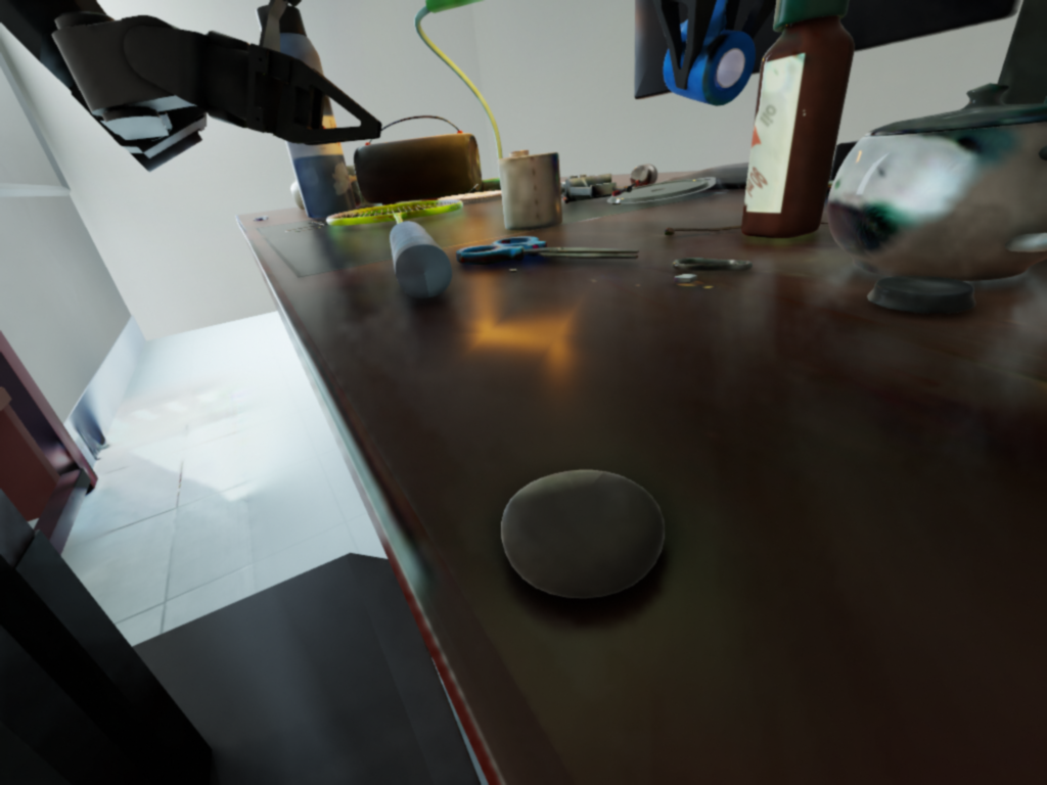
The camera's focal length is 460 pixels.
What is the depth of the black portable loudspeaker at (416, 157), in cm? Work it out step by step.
True size ≈ 26.4 cm
Endpoints: (353, 166), (478, 150)
Size in pixels = √((478 − 353)² + (166 − 150)²) = 126 px
Depth = focal length × true size / size in pixels = 460 × 26.4 / 126 = 96.4 cm
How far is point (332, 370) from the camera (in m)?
0.170
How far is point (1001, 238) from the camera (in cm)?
16.3
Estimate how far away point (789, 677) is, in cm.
5.9
